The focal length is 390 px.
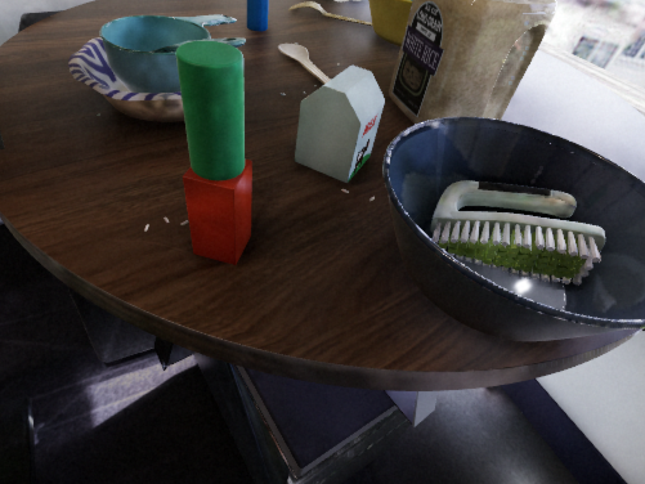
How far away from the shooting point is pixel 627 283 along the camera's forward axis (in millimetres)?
235

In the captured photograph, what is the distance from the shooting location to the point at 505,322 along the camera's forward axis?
0.640ft

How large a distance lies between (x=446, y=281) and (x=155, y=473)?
47.01 inches

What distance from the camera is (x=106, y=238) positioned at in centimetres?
24.3

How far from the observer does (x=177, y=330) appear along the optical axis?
21.3 centimetres

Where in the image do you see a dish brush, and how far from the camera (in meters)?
[549, 236], 0.244 meters

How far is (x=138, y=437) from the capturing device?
1119mm

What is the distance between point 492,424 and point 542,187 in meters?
1.260

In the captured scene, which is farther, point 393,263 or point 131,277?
point 393,263

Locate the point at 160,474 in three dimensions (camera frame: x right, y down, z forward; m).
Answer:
(-0.455, 0.651, 1.061)

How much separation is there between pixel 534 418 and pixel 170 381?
120.7 cm

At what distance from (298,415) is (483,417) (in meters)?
0.972

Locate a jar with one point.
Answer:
[469,19]

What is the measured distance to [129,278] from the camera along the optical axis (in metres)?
0.224

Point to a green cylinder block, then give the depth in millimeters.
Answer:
[219, 137], 183 millimeters

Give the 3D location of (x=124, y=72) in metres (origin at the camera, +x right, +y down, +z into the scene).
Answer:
(-0.167, -0.142, 0.320)

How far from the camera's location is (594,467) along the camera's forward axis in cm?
114.6

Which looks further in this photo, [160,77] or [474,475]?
[474,475]

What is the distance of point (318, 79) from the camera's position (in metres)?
0.445

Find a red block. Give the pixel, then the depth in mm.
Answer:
(213, 215), 216 mm

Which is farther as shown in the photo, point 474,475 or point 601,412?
point 474,475
